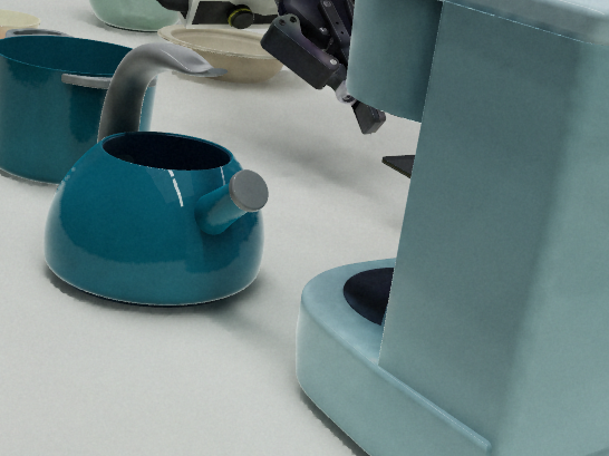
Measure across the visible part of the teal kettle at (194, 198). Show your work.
Actual size ~ 10.4 cm
Edges: (91, 148), (264, 233)
Size in pixels = sqrt((264 - 91)**2 + (233 - 148)**2) = 193 px
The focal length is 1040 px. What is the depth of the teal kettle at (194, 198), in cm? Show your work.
Distance from the camera = focal length * actual size / size in pixels = 1040 * 10.4 / 193 = 56.0 cm
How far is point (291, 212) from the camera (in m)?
0.725
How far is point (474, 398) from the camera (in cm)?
38.5
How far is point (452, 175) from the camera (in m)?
0.391
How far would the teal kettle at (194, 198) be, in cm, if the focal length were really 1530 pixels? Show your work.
Distance from the camera = focal length * actual size / size in pixels = 1530 * 10.4 / 193 = 82.4 cm
